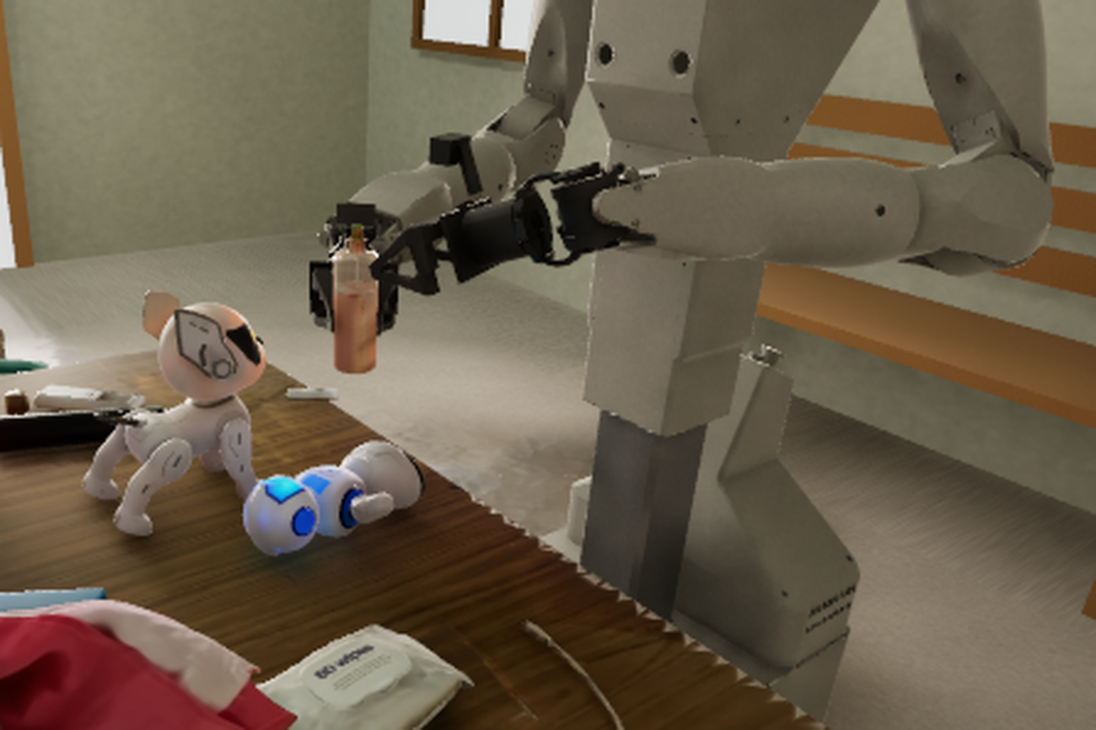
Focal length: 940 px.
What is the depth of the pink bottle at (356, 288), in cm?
101.1
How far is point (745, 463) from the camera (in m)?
1.56
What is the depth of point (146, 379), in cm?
122.8
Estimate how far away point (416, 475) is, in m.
0.91
